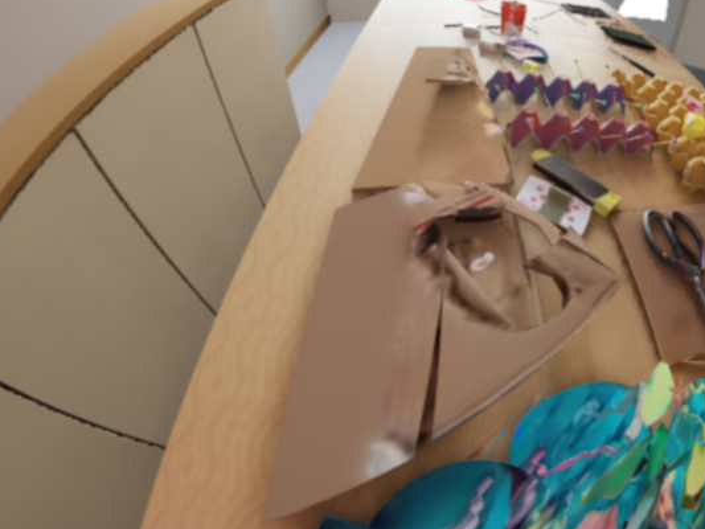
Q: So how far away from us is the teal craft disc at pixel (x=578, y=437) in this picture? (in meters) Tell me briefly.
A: Somewhere near 0.232 m.
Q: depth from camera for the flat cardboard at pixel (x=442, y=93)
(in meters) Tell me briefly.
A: Somewhere near 0.500 m.
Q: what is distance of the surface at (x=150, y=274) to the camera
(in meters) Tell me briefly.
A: Its depth is about 0.702 m.
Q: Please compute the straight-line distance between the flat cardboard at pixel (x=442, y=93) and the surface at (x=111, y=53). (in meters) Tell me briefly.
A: Straight line: 0.686 m.
